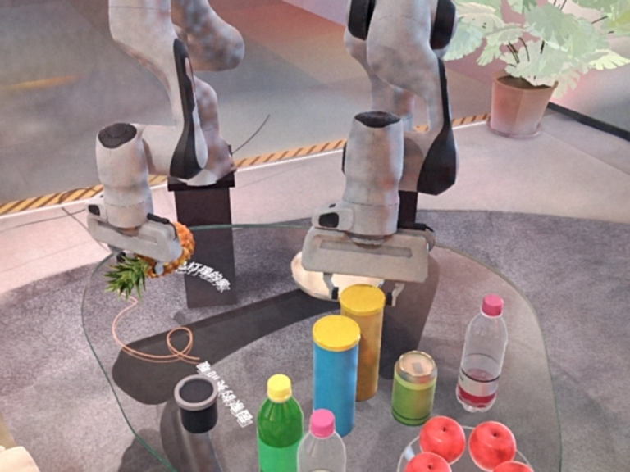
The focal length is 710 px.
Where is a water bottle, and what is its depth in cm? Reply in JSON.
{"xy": [475, 388], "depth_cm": 113.7}
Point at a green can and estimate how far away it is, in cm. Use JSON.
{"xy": [417, 411], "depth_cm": 112.5}
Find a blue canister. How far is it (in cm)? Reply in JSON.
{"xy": [341, 387], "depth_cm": 106.8}
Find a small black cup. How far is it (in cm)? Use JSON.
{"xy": [193, 405], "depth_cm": 109.6}
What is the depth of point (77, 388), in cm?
172.8
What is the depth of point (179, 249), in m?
1.349
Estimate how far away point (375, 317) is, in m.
1.102
